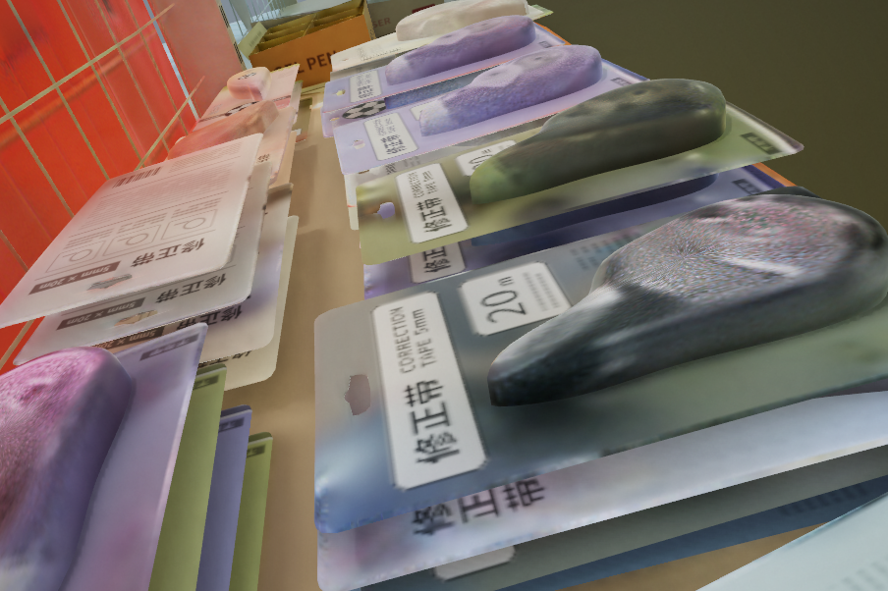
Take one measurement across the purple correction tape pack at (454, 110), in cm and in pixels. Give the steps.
Actual span ≈ 15.1 cm
Opposite edges: (336, 148), (610, 61)
Span in the image = sqrt((610 - 336)^2 + (148 - 61)^2) = 287 px
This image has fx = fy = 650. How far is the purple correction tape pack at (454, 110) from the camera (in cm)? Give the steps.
Depth = focal length * actual span / span in the image = 650 * 15.1 / 287 = 34.2 cm
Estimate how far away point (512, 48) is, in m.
0.397
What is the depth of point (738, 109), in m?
0.243
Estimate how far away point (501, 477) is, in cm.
12.9
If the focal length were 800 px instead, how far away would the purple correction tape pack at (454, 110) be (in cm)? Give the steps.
Depth = focal length * actual span / span in the image = 800 * 15.1 / 287 = 42.1 cm
